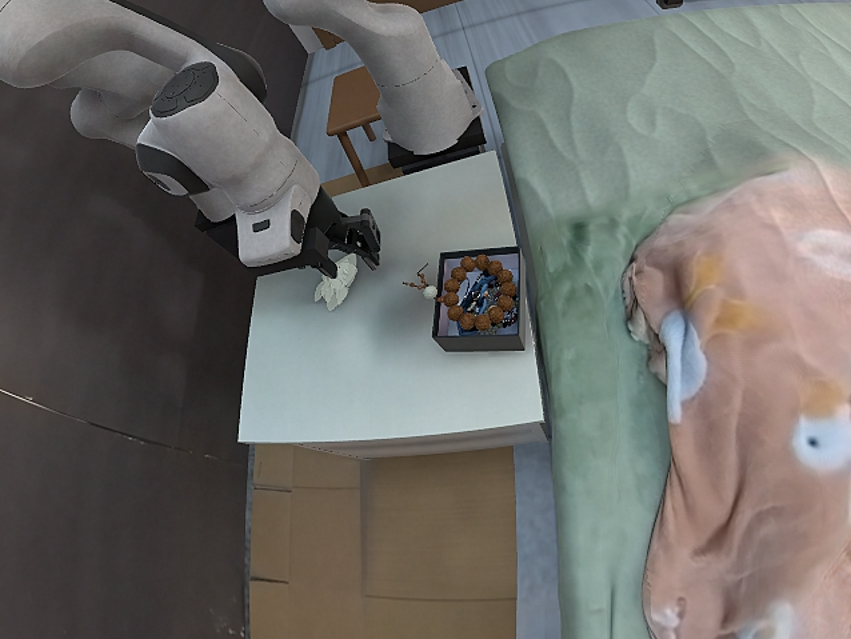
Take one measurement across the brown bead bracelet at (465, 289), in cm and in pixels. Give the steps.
Actual size: about 8.4 cm
Opposite edges: (446, 312), (489, 261)
Apparent size = sqrt((489 - 446)^2 + (312 - 261)^2) = 67 px
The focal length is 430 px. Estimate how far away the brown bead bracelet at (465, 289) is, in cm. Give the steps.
Depth = focal length * actual size / apparent size = 430 * 8.4 / 67 = 53.9 cm
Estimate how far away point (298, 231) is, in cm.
41.1
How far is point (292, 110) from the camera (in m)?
1.776
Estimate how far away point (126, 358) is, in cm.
80.8
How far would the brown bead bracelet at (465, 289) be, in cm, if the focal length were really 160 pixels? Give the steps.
Depth = focal length * actual size / apparent size = 160 * 8.4 / 67 = 20.1 cm
